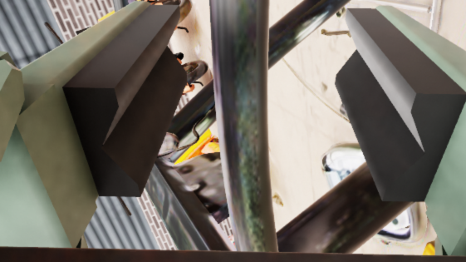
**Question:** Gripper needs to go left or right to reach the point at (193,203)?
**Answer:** It's left for the point at (193,203).

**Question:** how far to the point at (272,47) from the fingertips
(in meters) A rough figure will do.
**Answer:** My estimate: 0.25m.

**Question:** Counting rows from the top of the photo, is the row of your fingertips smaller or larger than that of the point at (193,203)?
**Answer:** The row number is smaller for the fingertips.

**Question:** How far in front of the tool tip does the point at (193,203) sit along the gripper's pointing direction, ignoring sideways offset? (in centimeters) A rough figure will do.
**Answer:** About 7cm along the axis.

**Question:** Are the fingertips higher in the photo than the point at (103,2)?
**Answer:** No.

